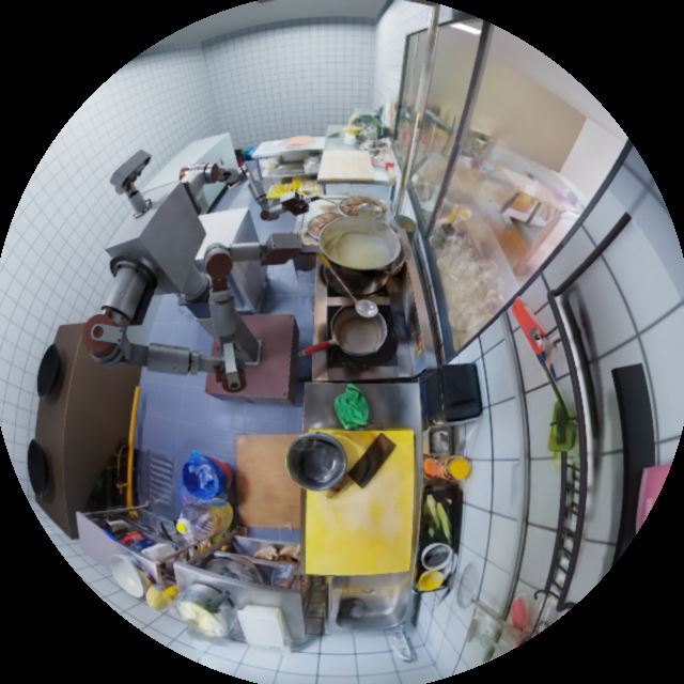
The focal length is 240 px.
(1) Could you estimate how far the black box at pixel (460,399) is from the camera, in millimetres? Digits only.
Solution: 612
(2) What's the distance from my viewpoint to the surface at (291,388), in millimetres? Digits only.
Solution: 1513
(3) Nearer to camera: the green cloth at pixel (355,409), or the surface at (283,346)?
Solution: green cloth at pixel (355,409)
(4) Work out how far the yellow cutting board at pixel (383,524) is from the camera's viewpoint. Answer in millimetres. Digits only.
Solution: 710
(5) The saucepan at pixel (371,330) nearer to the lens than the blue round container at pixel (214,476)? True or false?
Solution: True
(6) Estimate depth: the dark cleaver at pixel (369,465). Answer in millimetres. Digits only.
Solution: 803
